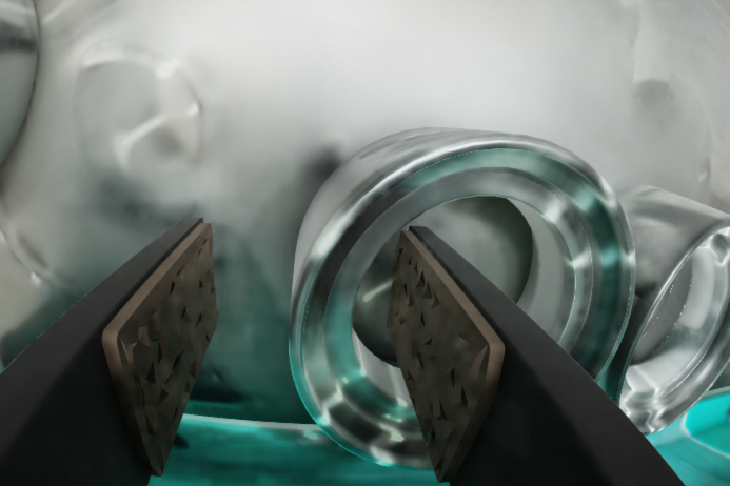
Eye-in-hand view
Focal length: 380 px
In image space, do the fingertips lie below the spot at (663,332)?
no
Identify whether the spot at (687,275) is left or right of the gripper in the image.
right
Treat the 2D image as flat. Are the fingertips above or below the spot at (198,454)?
above
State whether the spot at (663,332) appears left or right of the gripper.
right
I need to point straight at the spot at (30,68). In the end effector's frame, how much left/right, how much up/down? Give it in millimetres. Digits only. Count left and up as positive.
[73, 58]
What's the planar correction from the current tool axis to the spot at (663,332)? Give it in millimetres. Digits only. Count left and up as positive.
[-139, -27]
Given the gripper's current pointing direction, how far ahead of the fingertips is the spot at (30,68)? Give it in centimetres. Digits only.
1.2
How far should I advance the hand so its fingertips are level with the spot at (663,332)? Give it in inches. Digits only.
0.3
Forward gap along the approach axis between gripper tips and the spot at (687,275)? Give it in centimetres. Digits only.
0.8
